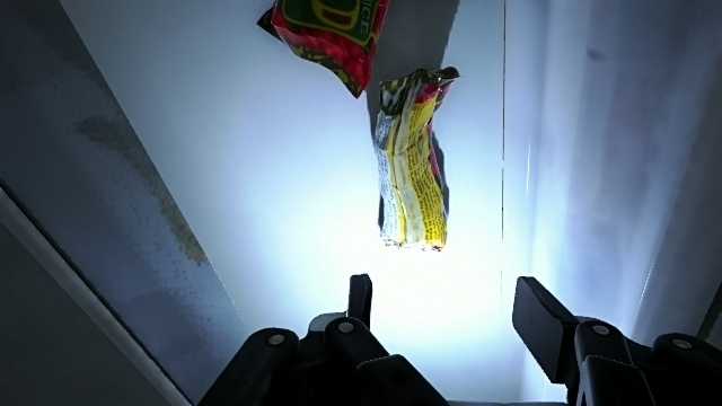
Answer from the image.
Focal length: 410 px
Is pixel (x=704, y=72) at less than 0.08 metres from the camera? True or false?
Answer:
False
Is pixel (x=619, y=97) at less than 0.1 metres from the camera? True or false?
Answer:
False
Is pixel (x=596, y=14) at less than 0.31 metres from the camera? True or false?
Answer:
True
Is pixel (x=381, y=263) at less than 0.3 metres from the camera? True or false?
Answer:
False
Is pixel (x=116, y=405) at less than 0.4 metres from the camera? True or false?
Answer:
True
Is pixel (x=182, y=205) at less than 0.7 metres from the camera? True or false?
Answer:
True
